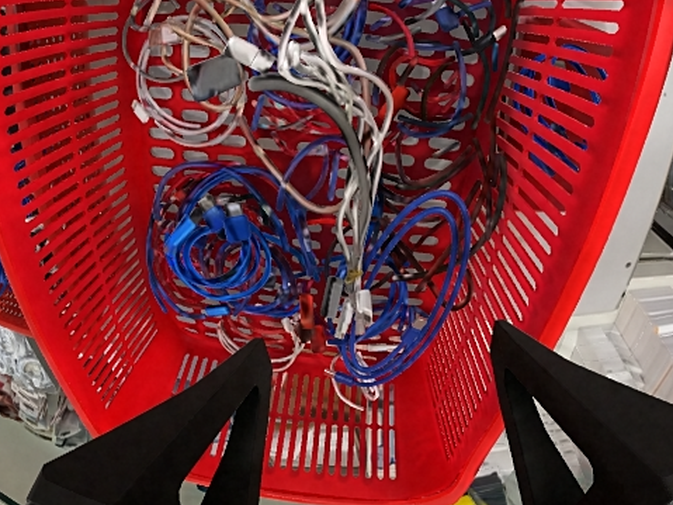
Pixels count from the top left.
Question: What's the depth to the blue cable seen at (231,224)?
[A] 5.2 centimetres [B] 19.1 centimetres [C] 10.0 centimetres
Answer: B

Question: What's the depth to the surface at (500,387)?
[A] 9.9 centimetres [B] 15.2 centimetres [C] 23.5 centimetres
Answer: A

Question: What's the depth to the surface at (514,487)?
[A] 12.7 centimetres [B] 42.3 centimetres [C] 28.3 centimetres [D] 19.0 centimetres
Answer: B

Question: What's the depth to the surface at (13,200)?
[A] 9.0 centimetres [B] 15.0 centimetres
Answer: B

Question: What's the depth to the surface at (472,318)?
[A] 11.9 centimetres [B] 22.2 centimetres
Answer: B

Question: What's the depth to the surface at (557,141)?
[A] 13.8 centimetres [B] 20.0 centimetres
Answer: A

